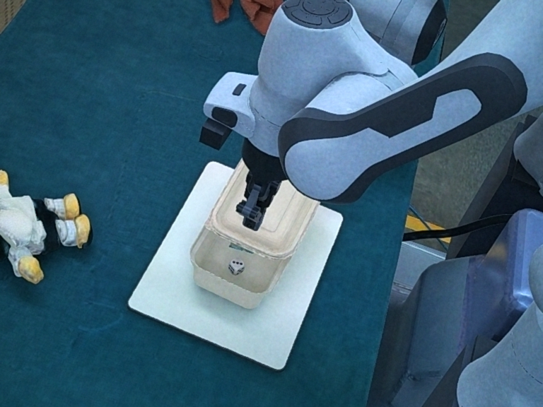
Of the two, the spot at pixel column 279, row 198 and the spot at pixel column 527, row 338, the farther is the spot at pixel column 279, row 198.
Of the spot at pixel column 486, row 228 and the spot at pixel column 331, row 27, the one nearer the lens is the spot at pixel column 331, row 27.
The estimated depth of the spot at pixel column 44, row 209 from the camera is 1175 millimetres.
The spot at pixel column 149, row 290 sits 1172 millimetres from the camera.
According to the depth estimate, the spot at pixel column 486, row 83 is 716 millimetres from the camera.
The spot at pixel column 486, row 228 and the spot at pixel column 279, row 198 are 523 millimetres apart.
